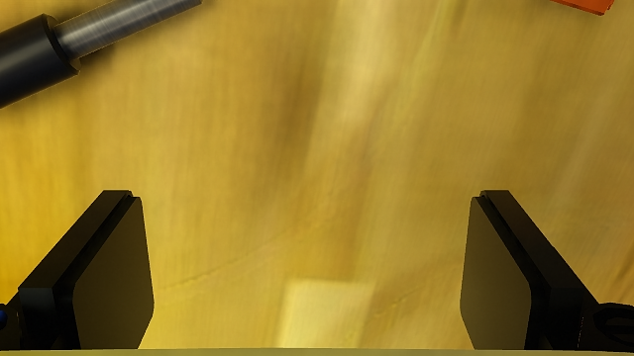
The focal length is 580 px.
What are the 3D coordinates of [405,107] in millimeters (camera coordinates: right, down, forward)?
(30, -24, 194)

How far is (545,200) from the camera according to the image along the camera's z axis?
0.731ft

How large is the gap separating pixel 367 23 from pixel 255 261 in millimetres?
96

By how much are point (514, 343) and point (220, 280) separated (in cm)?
14.2

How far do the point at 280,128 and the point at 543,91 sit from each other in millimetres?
91

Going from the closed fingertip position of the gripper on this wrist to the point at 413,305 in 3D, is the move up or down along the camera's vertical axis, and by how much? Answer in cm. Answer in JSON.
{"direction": "down", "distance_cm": 3.9}

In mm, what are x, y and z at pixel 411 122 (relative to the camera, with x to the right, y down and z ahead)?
(32, -19, 197)

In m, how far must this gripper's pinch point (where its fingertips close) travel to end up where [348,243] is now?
0.087

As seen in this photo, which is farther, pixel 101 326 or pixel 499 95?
pixel 499 95

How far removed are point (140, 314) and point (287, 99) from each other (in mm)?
89

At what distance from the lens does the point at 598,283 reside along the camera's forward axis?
0.250m

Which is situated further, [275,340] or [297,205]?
[275,340]

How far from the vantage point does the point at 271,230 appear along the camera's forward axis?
211 millimetres

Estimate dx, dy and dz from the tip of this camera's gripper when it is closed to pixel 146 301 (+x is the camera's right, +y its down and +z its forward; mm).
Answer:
(-35, 13, -8)

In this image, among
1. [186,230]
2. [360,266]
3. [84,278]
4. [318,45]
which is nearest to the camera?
[84,278]

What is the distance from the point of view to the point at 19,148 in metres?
0.181

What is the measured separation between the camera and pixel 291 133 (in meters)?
0.192

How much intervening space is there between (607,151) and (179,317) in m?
0.174

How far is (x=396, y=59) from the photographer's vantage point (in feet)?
0.607

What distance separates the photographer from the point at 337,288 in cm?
23.0

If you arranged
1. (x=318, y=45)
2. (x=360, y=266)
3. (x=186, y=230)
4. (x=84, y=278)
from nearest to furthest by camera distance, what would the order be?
(x=84, y=278), (x=318, y=45), (x=186, y=230), (x=360, y=266)

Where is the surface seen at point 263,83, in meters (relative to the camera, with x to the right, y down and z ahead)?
(-0.017, -0.030, 0.182)

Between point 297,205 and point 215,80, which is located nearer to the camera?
point 215,80

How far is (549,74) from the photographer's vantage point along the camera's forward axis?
0.196 metres

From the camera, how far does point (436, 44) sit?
184mm

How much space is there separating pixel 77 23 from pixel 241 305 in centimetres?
12.1

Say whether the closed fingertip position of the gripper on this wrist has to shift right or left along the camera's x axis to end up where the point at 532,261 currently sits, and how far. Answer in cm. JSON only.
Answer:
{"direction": "right", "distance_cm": 3.7}
